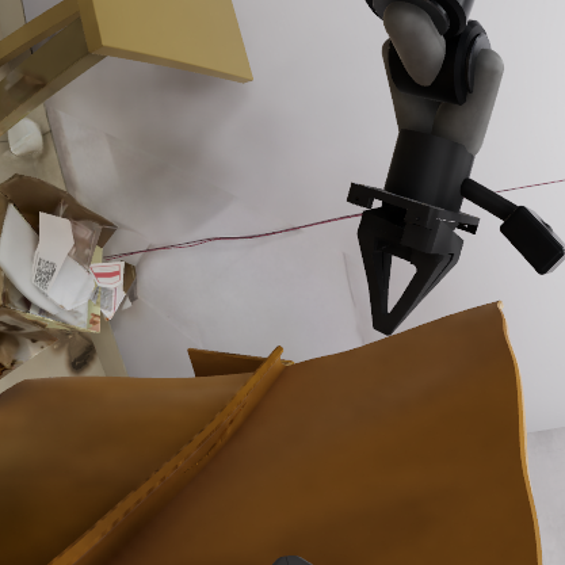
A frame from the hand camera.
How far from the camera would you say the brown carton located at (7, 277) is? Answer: Roughly 39.6 inches.
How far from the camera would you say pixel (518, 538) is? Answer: Roughly 3.4 inches.
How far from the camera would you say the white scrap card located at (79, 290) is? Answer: Roughly 50.0 inches.
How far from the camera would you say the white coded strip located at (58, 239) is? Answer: Roughly 47.1 inches.
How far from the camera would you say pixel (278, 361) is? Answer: Roughly 11.8 inches.
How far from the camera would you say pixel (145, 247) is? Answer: Roughly 56.9 inches.
